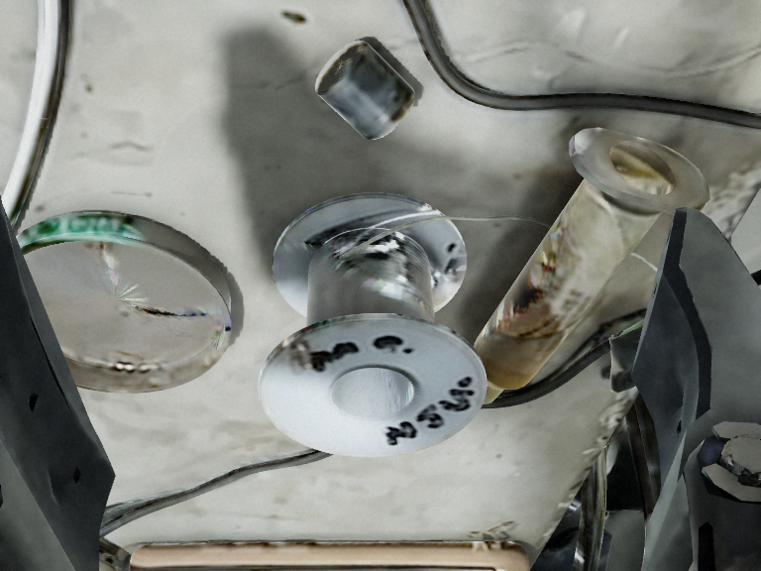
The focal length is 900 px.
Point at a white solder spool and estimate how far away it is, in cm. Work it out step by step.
Position in the image: (421, 380)
Edges: (375, 456), (419, 200)
Size in the image = √((419 − 375)² + (456 − 200)²) = 260 px
Physical size ≈ 6.4 cm
Depth = focal length × physical size / size in the image = 900 × 6.4 / 260 = 22.2 cm
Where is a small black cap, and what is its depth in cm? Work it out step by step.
Position in the image: (369, 97)
Edges: (331, 57), (398, 124)
Size in the image = √((398 − 331)² + (124 − 57)²) = 95 px
Physical size ≈ 2.0 cm
Depth = focal length × physical size / size in the image = 900 × 2.0 / 95 = 18.9 cm
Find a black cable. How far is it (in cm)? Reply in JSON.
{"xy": [119, 522], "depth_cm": 30.9}
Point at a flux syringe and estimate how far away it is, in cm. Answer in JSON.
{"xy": [632, 170], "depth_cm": 20.9}
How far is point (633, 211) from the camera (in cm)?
19.5
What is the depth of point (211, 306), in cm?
24.1
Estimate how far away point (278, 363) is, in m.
0.198
